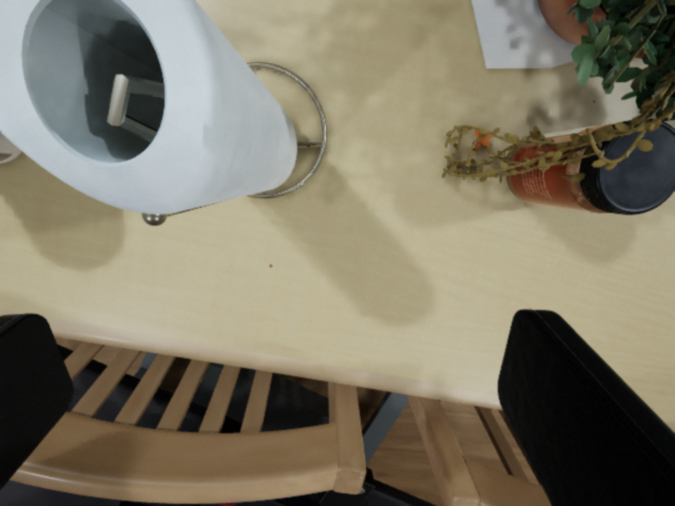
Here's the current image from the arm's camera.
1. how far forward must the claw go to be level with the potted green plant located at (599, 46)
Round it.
about 0.13 meters
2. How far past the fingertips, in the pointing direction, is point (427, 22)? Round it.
about 0.36 meters
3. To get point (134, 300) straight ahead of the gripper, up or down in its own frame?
down
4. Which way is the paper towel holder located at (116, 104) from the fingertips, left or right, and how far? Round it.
0.06 meters left
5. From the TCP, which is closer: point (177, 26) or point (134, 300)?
point (177, 26)
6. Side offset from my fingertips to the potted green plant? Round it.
0.13 meters right
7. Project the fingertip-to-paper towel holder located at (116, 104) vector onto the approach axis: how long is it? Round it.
about 0.05 meters
